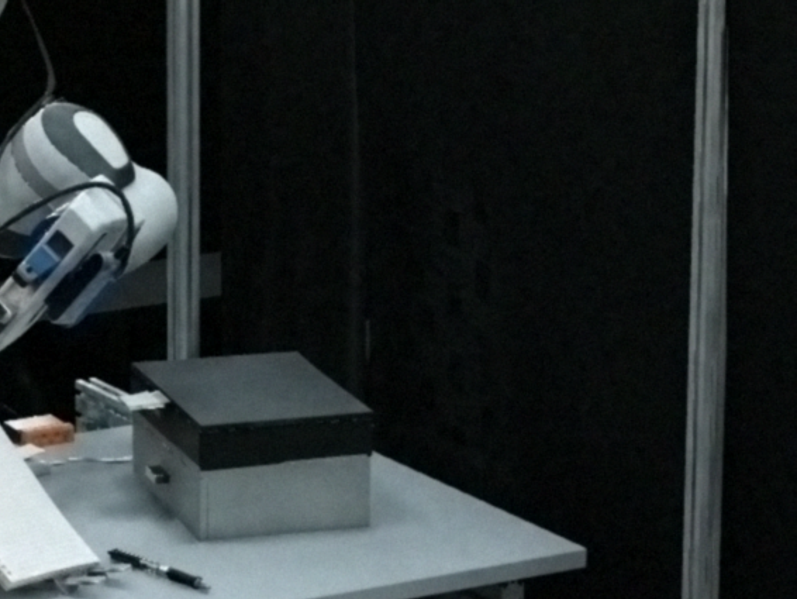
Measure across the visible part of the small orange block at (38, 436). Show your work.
True size ≈ 6.0 cm
Edges: (19, 439), (74, 431)
Apparent size = √((74 − 19)² + (439 − 431)²) = 56 px
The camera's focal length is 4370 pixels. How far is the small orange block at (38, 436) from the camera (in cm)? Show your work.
Depth = focal length × true size / apparent size = 4370 × 6.0 / 56 = 468.2 cm
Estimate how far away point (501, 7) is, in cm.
430.3
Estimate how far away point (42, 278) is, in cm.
414.2
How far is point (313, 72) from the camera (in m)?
4.995
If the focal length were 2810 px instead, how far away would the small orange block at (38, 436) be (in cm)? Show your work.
Depth = focal length × true size / apparent size = 2810 × 6.0 / 56 = 301.1 cm
